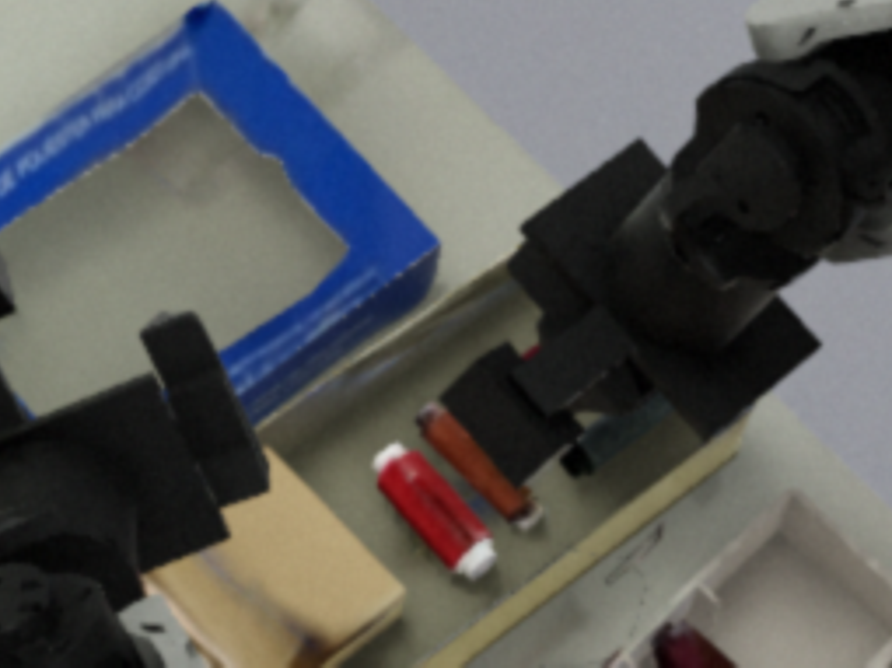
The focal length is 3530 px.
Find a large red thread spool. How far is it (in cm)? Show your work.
Location: (435, 522)
Edges: (381, 451), (486, 569)
Size in the image = sqrt((486 - 381)^2 + (569 - 451)^2) = 158 px
Actual size: about 6.1 cm
Depth = focal length * actual size / size in the image = 3530 * 6.1 / 158 = 136.3 cm
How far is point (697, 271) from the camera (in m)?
1.20
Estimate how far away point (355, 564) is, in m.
1.31
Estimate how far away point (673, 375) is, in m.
1.25
